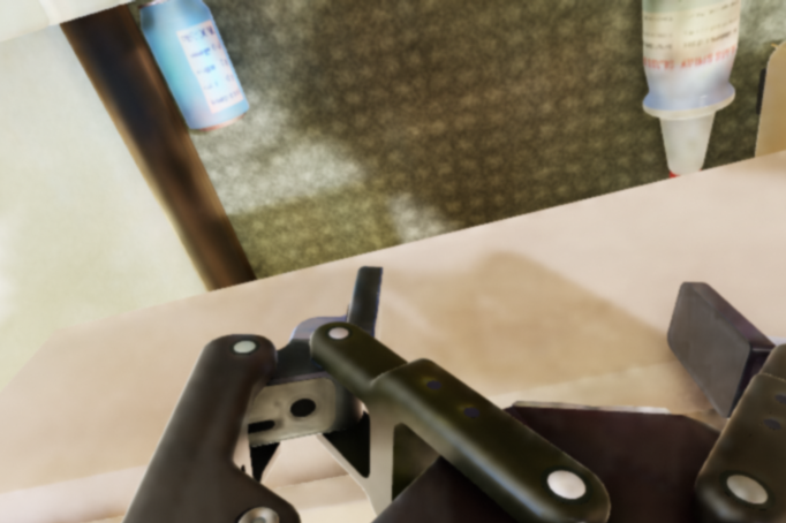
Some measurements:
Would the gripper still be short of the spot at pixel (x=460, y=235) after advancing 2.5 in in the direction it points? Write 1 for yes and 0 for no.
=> 1
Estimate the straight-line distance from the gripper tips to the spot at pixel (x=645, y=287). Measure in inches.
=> 2.0 in
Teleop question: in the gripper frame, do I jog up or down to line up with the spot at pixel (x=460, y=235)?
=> down
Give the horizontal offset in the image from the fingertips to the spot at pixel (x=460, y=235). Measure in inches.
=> left: 0.6 in
